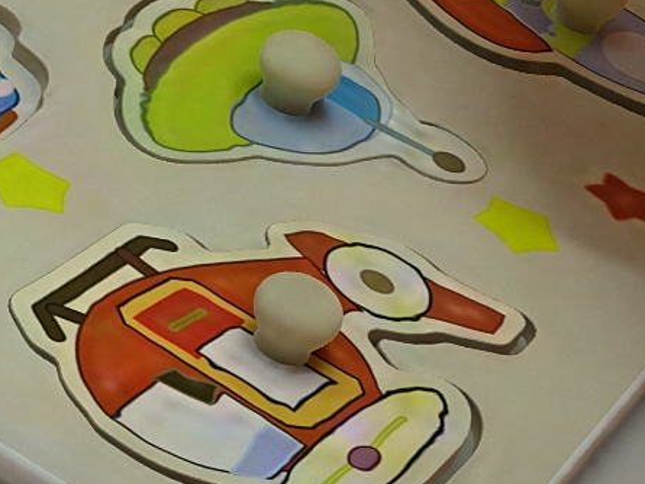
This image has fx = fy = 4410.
Q: Distance from camera: which is greater, the point at column 619, row 45 or the point at column 416, row 387?
A: point at column 619, row 45
Q: What distance is the point at column 521, row 358 from the camera at, in centimetres?
A: 62.4
Q: Compute the depth of the point at column 294, row 131 in camera coordinates. (in centimetres)
A: 64.9
Q: What depth does the camera see the point at column 597, row 407 at, in centimetres?
A: 62.1
Q: I want to know how far the point at column 294, row 131 is from the point at column 83, row 61. (in centimetres)
A: 3.3
Q: Can you measure the point at column 568, row 312 to the point at column 521, row 358, in centimetres?
A: 1.8
Q: Guess how far the point at column 83, row 61 is from the lens. (in centimetres)
A: 64.5
Q: I want to know how far the point at column 619, row 45 is from the point at column 416, row 387. (in centimetres)
A: 11.8
